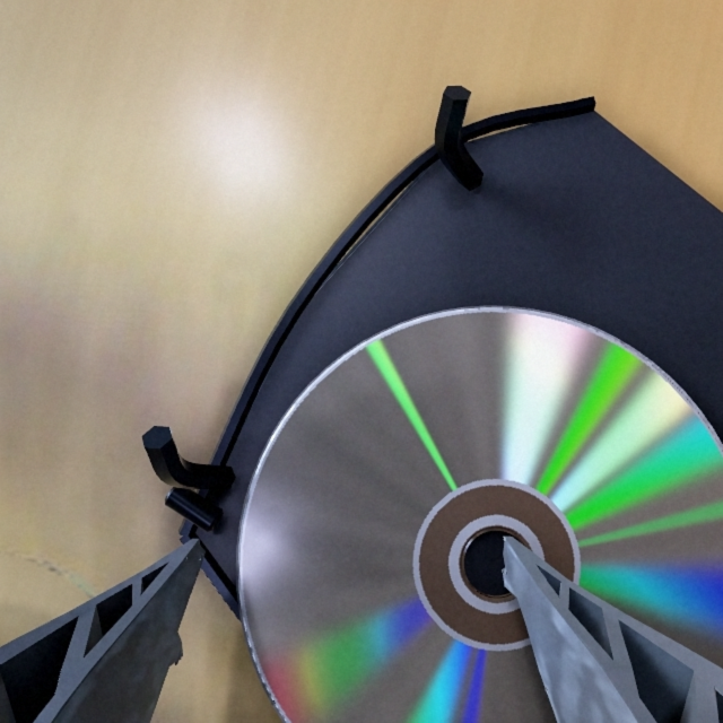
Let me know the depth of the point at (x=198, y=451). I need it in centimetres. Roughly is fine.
roughly 12 centimetres
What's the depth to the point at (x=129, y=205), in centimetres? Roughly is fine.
roughly 13 centimetres
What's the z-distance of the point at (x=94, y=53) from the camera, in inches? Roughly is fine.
roughly 5 inches
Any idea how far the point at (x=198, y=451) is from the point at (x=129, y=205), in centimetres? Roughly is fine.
roughly 7 centimetres
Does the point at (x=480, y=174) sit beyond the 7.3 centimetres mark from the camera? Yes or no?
yes
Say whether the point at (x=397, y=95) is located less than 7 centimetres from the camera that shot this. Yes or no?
no
